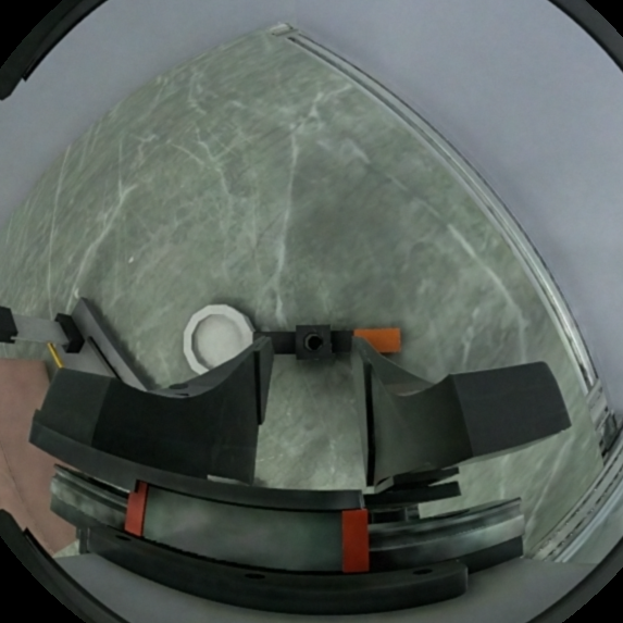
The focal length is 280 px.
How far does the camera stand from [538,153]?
152 millimetres

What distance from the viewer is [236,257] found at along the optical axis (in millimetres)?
187

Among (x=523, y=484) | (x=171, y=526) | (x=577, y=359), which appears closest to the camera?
(x=171, y=526)

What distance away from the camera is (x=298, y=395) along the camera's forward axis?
17.1cm

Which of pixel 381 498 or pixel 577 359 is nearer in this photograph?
pixel 381 498

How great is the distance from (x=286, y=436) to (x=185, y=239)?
16.0cm

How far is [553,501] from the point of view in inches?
5.48

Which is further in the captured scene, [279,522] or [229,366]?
[229,366]

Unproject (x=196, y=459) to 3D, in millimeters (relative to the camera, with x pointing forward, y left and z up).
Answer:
(64, 32, -40)

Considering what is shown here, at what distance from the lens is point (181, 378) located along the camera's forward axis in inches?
6.97

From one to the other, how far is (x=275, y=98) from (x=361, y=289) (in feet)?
0.677

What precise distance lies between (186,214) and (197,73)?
22.1cm

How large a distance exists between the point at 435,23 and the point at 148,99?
333mm

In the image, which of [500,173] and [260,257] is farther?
[500,173]

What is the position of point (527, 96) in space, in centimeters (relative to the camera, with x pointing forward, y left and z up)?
(12.2, -17.3, 17.4)

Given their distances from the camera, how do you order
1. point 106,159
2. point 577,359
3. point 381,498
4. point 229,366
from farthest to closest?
point 106,159
point 577,359
point 229,366
point 381,498

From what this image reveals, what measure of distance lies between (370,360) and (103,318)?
0.710 feet

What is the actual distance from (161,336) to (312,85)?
0.269m

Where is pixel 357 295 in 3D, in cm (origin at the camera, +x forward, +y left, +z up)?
(17.8, -3.0, 1.1)

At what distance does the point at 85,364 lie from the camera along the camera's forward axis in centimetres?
17.2

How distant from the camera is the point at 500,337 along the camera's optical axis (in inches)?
6.58

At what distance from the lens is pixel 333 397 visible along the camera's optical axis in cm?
17.0

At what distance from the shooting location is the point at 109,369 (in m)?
0.166
